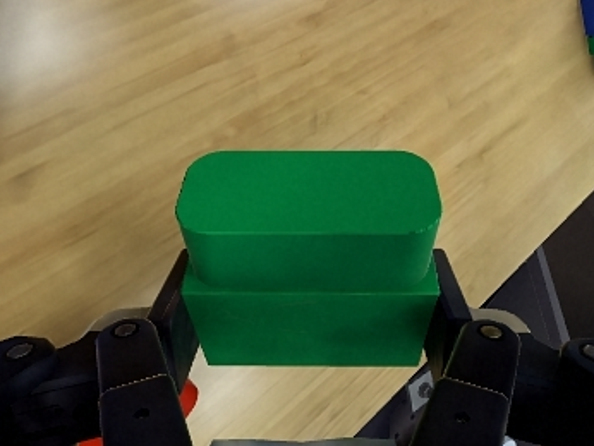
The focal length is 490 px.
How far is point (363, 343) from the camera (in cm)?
13.4
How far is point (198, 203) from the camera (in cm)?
10.9
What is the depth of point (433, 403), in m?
0.076
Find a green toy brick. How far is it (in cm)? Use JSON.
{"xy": [268, 242], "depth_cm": 10.5}
